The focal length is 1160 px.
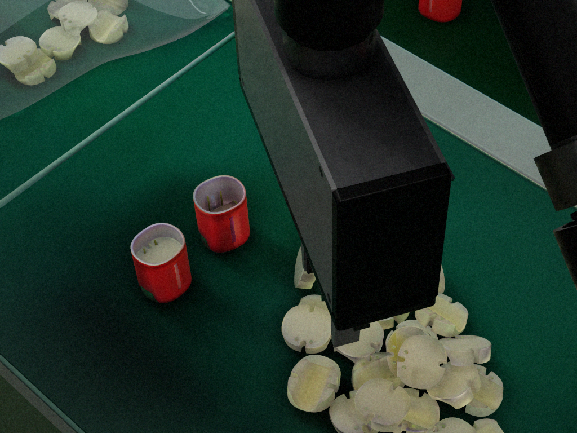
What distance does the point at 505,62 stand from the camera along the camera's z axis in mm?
783

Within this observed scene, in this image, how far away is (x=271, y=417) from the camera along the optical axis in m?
0.606

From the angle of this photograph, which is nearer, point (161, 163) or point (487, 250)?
point (487, 250)

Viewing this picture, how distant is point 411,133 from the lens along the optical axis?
1.405ft

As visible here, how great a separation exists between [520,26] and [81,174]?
0.422 m

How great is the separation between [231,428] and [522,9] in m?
0.322

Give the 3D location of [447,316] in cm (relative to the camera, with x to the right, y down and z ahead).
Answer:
(8.8, 5.5, 63.5)

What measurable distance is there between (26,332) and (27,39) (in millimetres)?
231

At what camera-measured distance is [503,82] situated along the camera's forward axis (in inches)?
30.36

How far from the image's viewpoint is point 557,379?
0.614 metres

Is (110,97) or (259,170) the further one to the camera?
(110,97)

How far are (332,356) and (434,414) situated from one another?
0.215ft

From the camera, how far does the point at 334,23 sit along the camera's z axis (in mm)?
421

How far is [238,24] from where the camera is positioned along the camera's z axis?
20.57 inches

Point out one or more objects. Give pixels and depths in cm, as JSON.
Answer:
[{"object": "bagged white insert", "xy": [13, 55], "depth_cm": 77.2}, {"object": "white inserts", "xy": [66, 44], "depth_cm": 79.1}, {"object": "red case", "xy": [219, 222], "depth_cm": 65.7}, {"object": "loose white insert", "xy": [387, 404], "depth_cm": 58.9}]

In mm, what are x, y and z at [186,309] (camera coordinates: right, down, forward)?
(-57, 53, 653)

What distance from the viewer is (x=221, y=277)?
0.667 metres

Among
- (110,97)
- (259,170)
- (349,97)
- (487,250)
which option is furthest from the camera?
(110,97)
